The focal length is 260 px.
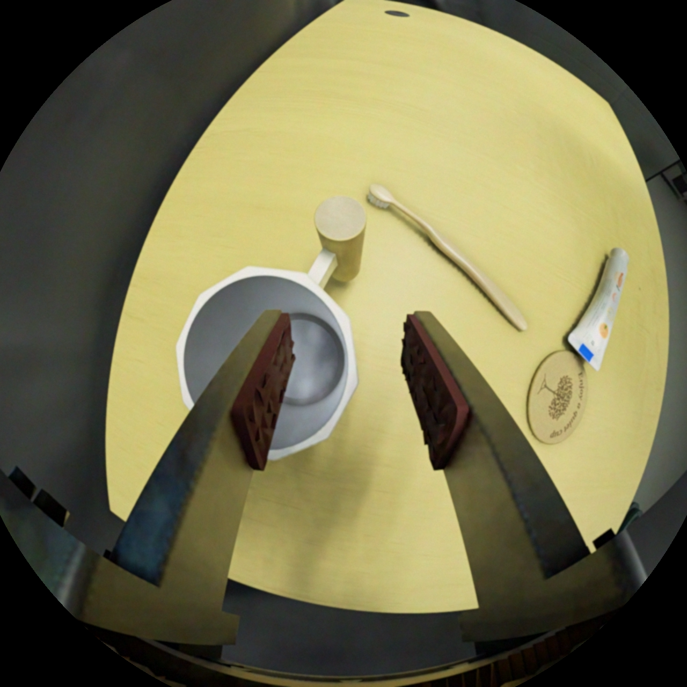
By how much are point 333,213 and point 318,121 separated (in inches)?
8.83

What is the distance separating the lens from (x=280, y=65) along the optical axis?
0.747 ft

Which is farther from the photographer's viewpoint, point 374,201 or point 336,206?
point 374,201

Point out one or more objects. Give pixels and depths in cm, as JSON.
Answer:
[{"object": "round coaster", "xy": [556, 414], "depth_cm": 20.2}, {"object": "white toothpaste tube", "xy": [594, 335], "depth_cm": 18.4}, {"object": "wooden toothbrush", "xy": [502, 300], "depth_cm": 20.1}]

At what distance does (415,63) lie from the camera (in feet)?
0.748

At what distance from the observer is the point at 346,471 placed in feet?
0.674

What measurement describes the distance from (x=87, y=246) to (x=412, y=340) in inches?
12.45

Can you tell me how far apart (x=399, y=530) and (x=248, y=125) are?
46.2cm

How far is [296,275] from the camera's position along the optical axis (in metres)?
0.106

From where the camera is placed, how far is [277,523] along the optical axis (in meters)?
0.203

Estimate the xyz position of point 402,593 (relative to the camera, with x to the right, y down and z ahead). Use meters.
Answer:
(0.066, 0.281, 0.198)

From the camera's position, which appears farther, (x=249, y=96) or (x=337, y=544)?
(x=249, y=96)

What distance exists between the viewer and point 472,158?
0.219m

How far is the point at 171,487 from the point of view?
0.075 ft

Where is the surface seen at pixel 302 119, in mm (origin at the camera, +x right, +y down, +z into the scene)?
(-46, -253, 221)

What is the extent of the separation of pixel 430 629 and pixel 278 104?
112.4 cm

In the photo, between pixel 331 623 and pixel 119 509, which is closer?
pixel 119 509

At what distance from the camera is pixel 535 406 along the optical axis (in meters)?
0.202
